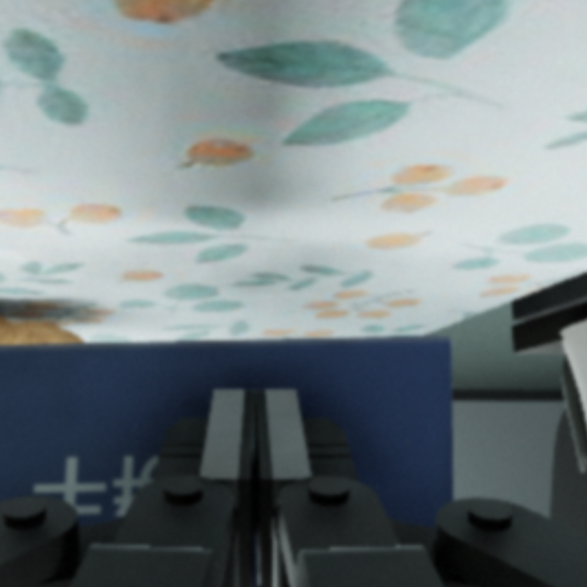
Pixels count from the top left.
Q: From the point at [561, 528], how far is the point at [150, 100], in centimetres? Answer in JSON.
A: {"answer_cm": 20.1}
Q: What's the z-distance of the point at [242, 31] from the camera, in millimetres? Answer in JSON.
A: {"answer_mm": 241}
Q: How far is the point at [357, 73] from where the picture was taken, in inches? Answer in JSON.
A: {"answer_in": 10.5}
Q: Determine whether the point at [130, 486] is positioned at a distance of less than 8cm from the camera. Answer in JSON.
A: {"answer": false}
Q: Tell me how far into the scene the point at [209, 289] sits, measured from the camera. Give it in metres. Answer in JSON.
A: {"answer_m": 0.503}
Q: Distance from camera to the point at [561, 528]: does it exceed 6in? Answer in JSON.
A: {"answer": false}
